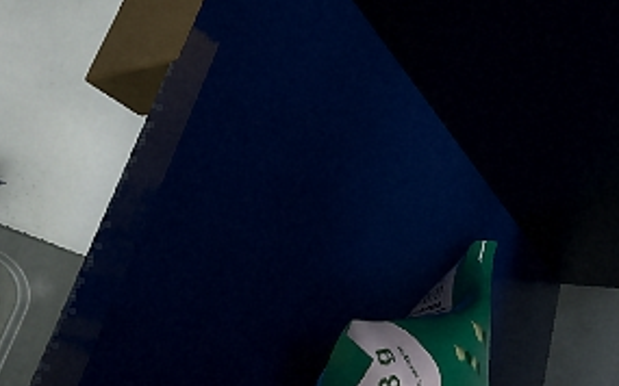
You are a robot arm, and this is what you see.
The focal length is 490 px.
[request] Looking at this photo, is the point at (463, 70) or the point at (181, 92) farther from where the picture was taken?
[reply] The point at (463, 70).
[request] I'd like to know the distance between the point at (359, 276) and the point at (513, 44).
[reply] Around 0.099 m.
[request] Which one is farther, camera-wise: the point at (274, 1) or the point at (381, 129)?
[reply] The point at (381, 129).
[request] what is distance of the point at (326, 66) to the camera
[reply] Around 0.175 m.
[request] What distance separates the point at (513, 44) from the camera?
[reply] Around 0.170 m.
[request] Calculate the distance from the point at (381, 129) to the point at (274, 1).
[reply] Around 0.057 m.
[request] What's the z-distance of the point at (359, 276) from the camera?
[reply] Around 0.182 m.
